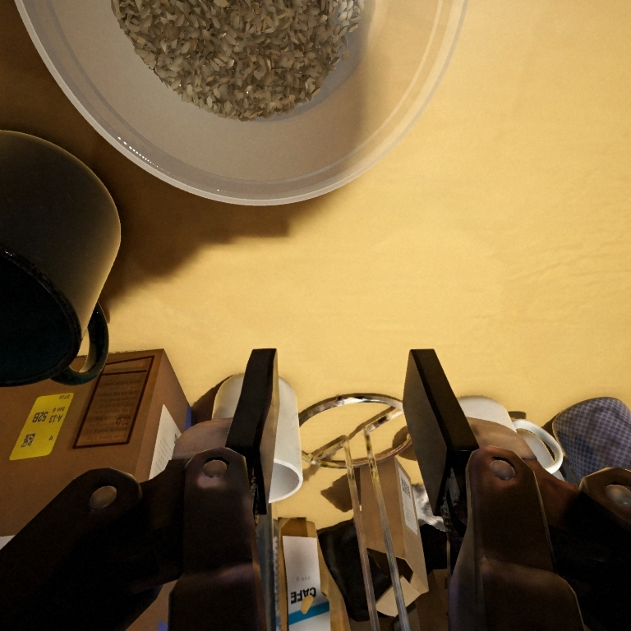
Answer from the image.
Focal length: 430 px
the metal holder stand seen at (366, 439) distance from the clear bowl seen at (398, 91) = 33.4 centimeters
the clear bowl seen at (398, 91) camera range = 16.3 centimeters
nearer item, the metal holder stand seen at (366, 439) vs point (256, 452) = Point (256, 452)
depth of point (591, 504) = 7.2 centimeters
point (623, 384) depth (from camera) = 42.7 centimeters
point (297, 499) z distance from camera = 55.3 centimeters
